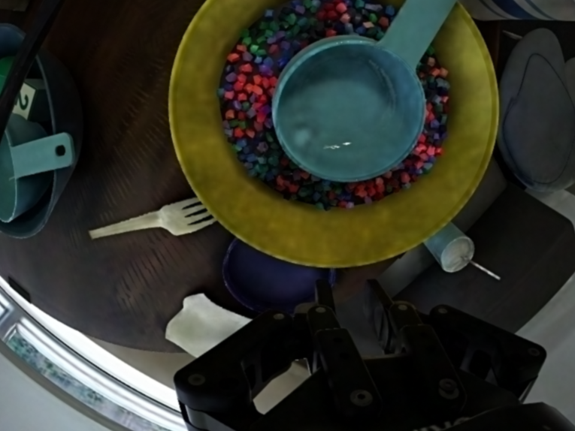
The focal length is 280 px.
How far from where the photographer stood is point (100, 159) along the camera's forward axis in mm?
201

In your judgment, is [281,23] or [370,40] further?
[281,23]

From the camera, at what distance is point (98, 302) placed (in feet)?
0.90

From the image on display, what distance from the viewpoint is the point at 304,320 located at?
0.12 metres

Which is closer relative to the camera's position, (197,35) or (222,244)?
(197,35)

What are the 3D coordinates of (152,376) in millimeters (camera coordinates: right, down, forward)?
(-406, 483, 686)

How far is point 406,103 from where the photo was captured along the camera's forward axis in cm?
14.7

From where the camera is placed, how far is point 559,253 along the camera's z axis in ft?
2.07

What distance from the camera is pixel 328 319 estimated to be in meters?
0.11

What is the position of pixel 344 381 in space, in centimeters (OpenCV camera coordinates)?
(1.6, 4.5, 6.7)

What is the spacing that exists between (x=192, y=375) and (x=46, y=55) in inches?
8.21

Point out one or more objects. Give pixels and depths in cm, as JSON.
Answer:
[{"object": "white fork", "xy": [177, 218], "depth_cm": 20.9}, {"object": "teal measuring cup", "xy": [365, 96], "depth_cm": 15.6}]

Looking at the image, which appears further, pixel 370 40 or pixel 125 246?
pixel 125 246

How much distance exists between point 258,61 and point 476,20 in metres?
0.17

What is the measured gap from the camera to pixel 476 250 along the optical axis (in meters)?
0.93

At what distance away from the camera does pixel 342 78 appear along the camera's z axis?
0.15 m

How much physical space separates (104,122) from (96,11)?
0.10 m

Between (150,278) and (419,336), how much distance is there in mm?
247
